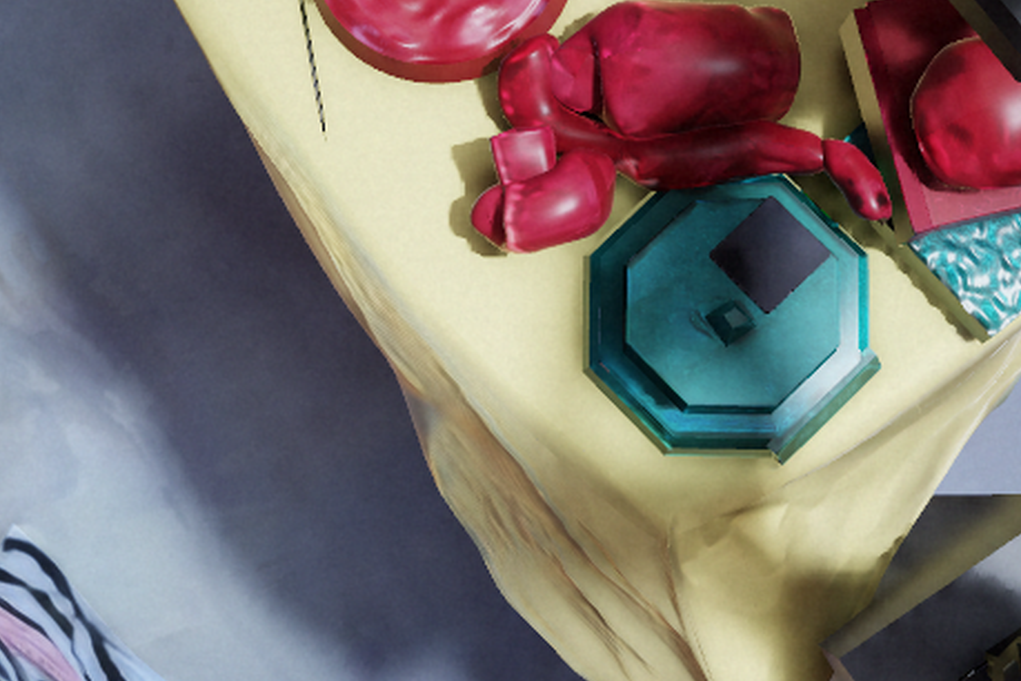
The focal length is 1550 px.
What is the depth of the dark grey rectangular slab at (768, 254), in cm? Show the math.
Real size ≈ 4.2 cm
Edge pixels: (737, 286), (800, 223)
Size in pixels = sqrt((800 - 737)^2 + (286 - 223)^2) = 89 px
Depth = focal length * real size / size in pixels = 1550 * 4.2 / 89 = 73.1 cm
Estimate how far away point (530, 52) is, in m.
0.77
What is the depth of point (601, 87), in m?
0.76
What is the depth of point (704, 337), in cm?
73.0
